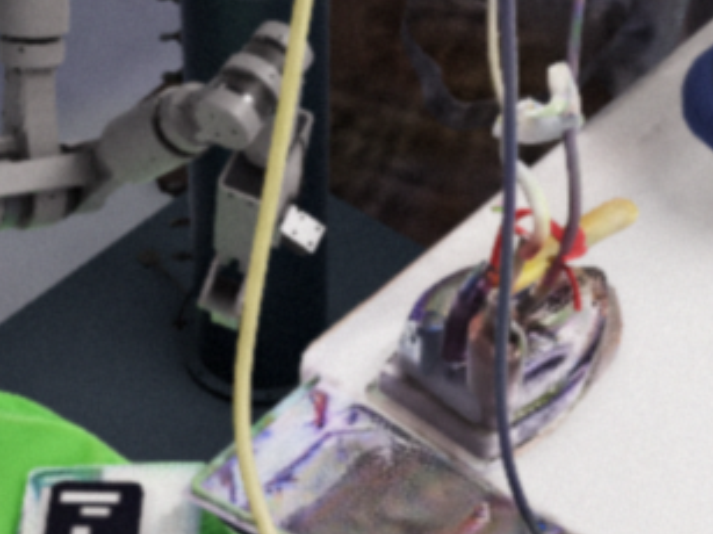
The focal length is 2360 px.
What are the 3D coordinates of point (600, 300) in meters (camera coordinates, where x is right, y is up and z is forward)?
(0.213, -0.029, 2.062)

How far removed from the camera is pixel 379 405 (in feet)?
6.587

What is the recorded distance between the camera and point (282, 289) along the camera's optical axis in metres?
2.602

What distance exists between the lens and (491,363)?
1882 millimetres

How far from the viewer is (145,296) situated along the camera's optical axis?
2833 millimetres

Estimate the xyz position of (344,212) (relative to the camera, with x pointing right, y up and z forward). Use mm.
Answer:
(-15, 68, 2949)

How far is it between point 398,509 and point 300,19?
1.717ft

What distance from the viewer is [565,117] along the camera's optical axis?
5.834ft

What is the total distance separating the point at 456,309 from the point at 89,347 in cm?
94.2

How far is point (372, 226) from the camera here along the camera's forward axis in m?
2.930

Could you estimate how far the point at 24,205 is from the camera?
1.889 m

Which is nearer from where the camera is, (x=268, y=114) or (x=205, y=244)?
(x=268, y=114)

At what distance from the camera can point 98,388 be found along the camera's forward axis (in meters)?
2.718

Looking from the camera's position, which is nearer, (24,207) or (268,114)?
(268,114)

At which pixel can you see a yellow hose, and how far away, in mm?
(261, 247), 1648 mm

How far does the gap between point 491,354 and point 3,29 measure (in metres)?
0.463

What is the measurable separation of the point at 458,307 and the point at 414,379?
0.103 m

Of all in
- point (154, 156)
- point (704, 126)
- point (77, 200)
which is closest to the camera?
point (154, 156)
